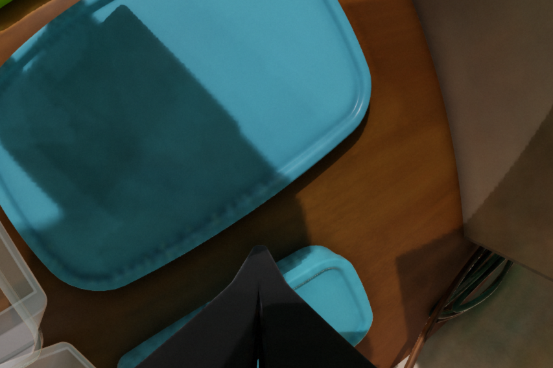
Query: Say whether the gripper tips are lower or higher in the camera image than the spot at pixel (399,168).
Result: Lower.
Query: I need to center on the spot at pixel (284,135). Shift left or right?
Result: Right.
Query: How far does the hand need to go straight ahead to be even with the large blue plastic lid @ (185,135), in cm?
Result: 2.9 cm.
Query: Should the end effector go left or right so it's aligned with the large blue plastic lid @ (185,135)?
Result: Left.
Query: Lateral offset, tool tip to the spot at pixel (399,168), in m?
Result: 0.084 m to the right.
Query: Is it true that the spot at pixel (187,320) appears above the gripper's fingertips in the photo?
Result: No.
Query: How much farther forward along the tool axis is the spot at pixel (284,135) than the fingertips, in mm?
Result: 43 mm.
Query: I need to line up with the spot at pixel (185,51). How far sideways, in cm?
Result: 3.1 cm to the left.
